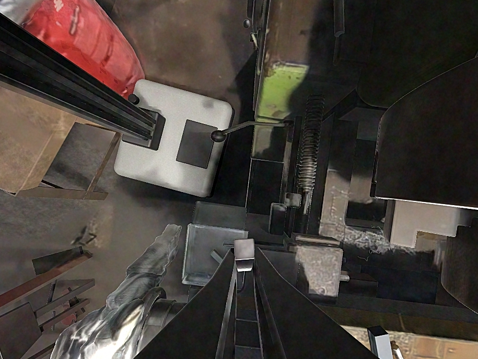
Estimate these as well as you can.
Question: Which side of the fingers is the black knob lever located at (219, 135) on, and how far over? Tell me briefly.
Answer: 50 millimeters left, more or less.

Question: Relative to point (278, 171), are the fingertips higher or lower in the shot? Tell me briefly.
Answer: In the shot, the fingertips appear lower than point (278, 171).

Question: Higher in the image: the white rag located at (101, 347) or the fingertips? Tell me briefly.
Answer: The fingertips are higher in the image.

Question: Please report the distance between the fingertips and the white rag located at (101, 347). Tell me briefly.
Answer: Around 328 millimeters, I'd say.

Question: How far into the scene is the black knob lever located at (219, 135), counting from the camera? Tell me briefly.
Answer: 508 millimeters from the camera.

